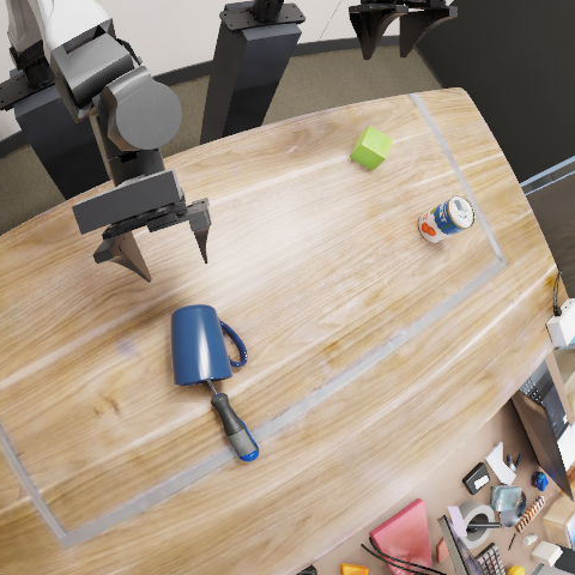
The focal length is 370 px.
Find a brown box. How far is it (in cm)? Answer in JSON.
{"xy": [569, 514], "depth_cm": 83.8}
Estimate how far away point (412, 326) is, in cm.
67.9
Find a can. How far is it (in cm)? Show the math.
Location: (453, 218)
Endpoints: (438, 204), (453, 234)
Size in pixels = √((453 - 438)² + (234 - 204)²) = 34 px
Actual size ≈ 6.3 cm
Distance = focal length · actual size / size in pixels = 370 · 6.3 / 34 = 68.6 cm
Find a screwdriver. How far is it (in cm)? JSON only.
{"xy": [249, 454], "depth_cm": 49.5}
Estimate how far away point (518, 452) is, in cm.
89.0
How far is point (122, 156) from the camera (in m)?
0.302
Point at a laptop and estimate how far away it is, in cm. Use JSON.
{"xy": [551, 417], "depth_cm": 94.7}
